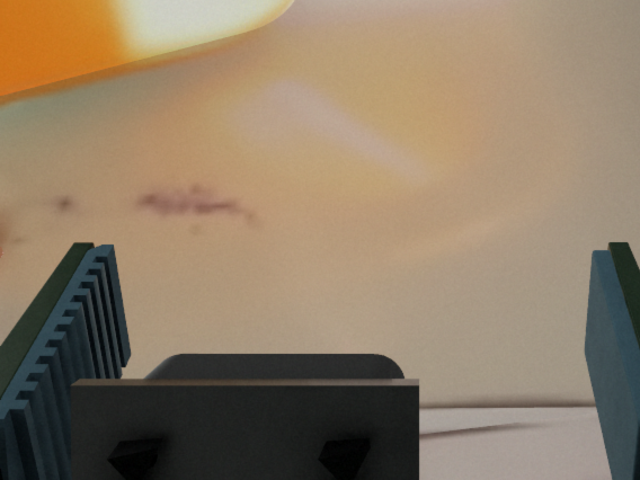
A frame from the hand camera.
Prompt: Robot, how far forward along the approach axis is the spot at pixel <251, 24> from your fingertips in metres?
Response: 0.238

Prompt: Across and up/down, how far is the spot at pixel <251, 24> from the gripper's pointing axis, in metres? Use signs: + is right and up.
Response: -0.059, -0.028

